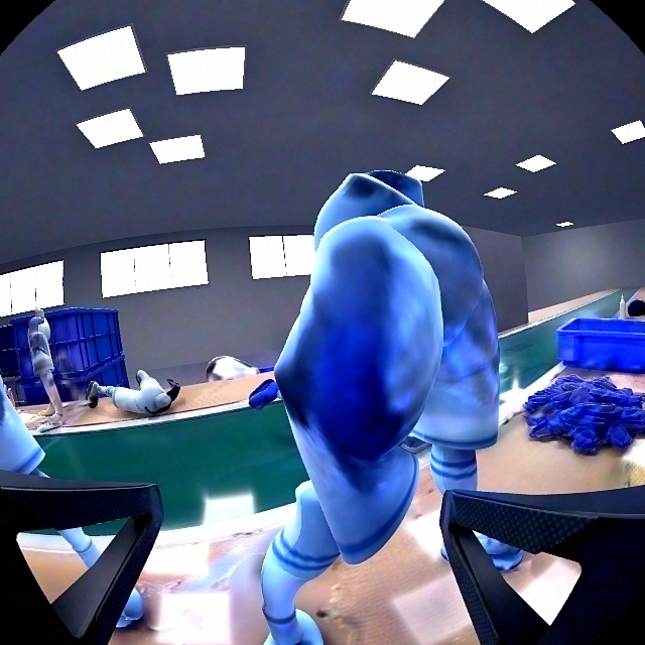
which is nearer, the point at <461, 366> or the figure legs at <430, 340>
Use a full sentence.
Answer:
Comparing the point at <461, 366> and the figure legs at <430, 340>, the smaller distance from the camera belongs to the figure legs at <430, 340>.
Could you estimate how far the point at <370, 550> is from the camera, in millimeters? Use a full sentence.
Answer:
Seen from the camera, the point at <370, 550> lies at a depth of 83 mm.
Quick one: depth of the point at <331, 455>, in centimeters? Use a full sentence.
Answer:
From the lens, the point at <331, 455> is about 8.6 cm away.
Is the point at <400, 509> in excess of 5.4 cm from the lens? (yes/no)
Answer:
Yes.
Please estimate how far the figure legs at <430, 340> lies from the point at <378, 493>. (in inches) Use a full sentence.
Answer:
In the real scene, the figure legs at <430, 340> and the point at <378, 493> are separated by 2.2 in, point to point.
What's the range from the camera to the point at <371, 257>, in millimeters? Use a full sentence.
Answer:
From the lens, the point at <371, 257> is about 98 mm away.
